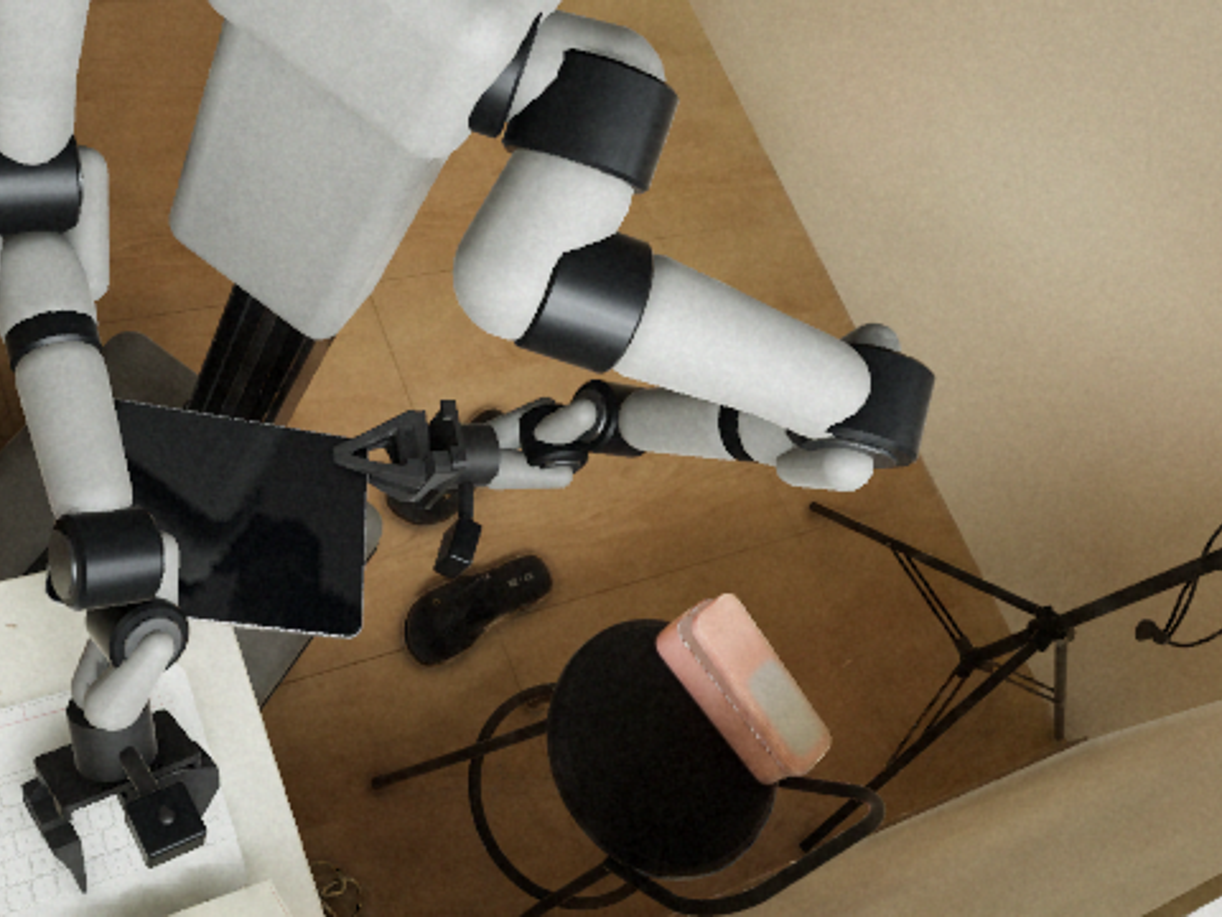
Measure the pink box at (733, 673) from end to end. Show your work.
Actual size ≈ 22.6 cm
Endpoints: (686, 611), (806, 771)
Apparent size = √((806 − 686)² + (771 − 611)²) = 200 px
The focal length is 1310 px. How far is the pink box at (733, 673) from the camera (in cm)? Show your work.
Distance = focal length × actual size / apparent size = 1310 × 22.6 / 200 = 148.0 cm
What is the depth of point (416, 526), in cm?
206.5
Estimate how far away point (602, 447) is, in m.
1.117
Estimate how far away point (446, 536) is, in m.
1.134
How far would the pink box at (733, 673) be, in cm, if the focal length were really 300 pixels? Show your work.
Distance = focal length × actual size / apparent size = 300 × 22.6 / 200 = 33.9 cm
